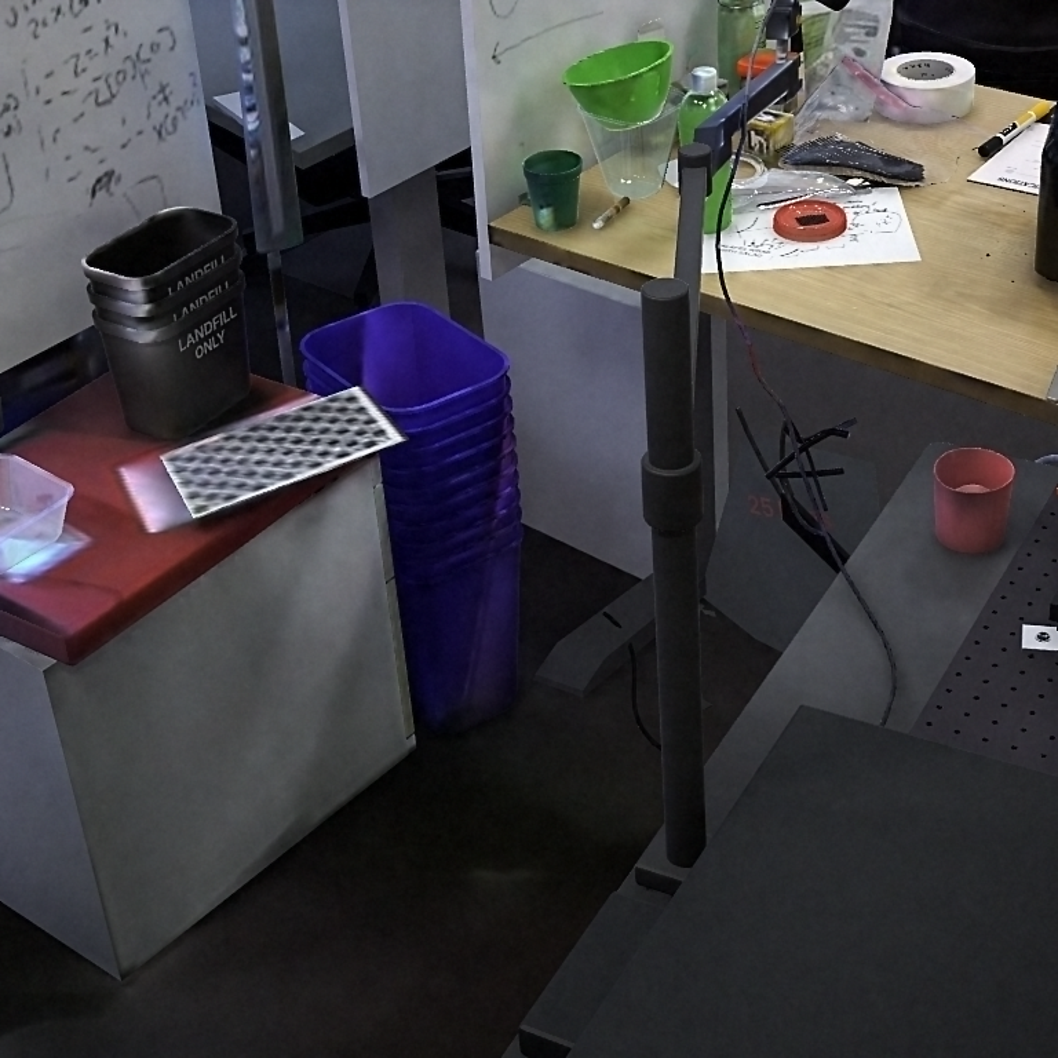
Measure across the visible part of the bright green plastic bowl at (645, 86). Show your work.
Real size ≈ 14.0 cm
Edge pixels: (562, 81), (670, 81)
Apparent size = 670 - 562 = 108 px
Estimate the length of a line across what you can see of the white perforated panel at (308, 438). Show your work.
Real size ≈ 28.9 cm
Edge pixels: (176, 487), (385, 411)
Apparent size = √((385 - 176)² + (487 - 411)²) = 222 px
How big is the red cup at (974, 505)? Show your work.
Real size ≈ 10.6 cm
Edge pixels: (974, 448), (974, 553)
Apparent size = 553 - 448 = 105 px
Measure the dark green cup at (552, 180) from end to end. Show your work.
Real size ≈ 10.7 cm
Edge pixels: (552, 150), (552, 231)
Apparent size = 231 - 150 = 81 px
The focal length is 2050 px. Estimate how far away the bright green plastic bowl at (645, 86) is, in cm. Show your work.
Distance = focal length · real size / apparent size = 2050 · 14.0 / 108 = 265.7 cm
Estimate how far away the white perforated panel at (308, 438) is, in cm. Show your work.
Distance = focal length · real size / apparent size = 2050 · 28.9 / 222 = 266.9 cm
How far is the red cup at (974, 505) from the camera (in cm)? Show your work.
Distance = focal length · real size / apparent size = 2050 · 10.6 / 105 = 207.0 cm
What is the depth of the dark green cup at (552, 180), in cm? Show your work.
Distance = focal length · real size / apparent size = 2050 · 10.7 / 81 = 270.8 cm
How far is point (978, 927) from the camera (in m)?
1.490
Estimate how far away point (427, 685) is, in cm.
292.8
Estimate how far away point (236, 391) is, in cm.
268.7
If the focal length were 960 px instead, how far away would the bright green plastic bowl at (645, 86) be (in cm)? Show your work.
Distance = focal length · real size / apparent size = 960 · 14.0 / 108 = 124.4 cm
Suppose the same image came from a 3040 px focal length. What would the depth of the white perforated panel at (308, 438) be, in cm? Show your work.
Distance = focal length · real size / apparent size = 3040 · 28.9 / 222 = 395.7 cm
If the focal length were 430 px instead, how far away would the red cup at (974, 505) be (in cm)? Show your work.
Distance = focal length · real size / apparent size = 430 · 10.6 / 105 = 43.4 cm
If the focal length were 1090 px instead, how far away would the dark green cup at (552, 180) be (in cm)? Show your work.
Distance = focal length · real size / apparent size = 1090 · 10.7 / 81 = 144.0 cm
